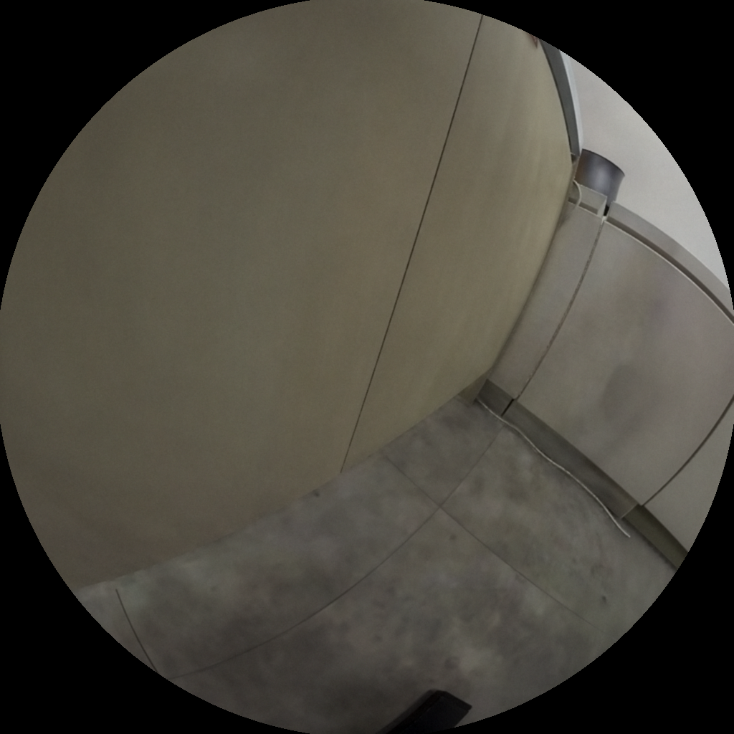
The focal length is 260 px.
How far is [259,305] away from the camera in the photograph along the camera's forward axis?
4.19 inches

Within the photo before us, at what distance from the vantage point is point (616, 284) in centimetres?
37.7

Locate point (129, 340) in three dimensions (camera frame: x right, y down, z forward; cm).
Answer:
(-9.2, -1.0, 6.8)

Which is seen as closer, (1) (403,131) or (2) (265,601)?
(1) (403,131)

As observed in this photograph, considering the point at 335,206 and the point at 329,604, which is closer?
the point at 335,206

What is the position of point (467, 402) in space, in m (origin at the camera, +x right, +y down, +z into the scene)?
(0.321, 0.113, 0.767)

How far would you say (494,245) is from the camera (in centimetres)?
24.6

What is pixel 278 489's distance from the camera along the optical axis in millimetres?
216

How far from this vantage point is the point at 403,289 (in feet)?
0.581

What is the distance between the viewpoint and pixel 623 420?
41.7 centimetres

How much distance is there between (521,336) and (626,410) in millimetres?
370

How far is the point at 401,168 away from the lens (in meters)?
0.109

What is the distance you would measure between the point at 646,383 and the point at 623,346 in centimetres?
11.9

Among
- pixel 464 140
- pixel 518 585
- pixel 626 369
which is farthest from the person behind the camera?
pixel 626 369

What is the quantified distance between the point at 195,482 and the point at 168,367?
0.306ft

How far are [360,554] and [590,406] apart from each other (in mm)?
650

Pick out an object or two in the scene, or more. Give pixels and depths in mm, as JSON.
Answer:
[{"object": "cabinet door", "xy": [492, 175], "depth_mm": 165}]

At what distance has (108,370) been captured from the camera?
6.5cm
